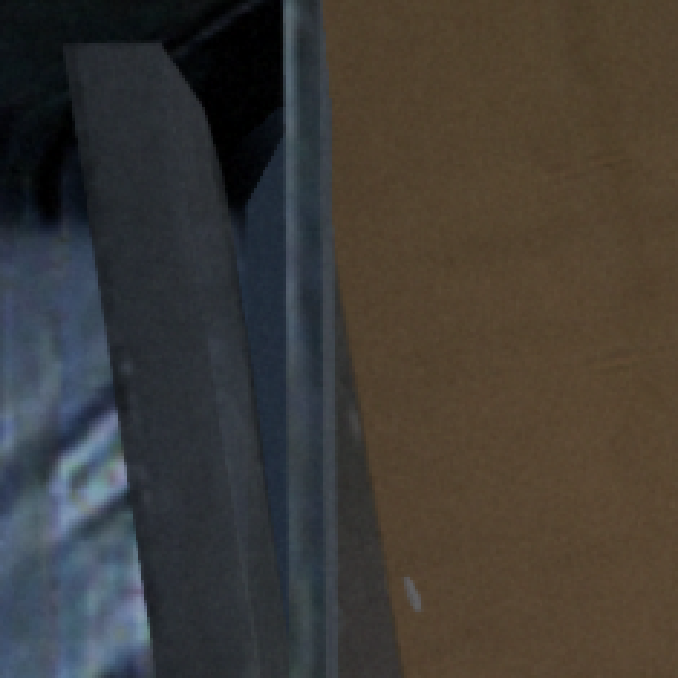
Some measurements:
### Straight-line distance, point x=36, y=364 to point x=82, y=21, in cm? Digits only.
3.0

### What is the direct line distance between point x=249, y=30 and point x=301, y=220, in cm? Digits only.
1.8

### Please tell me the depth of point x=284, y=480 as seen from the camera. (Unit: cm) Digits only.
12.9

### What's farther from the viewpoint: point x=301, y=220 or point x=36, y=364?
point x=36, y=364

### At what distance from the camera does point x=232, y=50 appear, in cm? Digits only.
12.4

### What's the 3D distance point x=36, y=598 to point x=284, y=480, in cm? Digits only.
2.3

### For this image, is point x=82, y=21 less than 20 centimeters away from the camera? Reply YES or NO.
YES

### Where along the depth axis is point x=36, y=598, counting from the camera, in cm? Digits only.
13.1

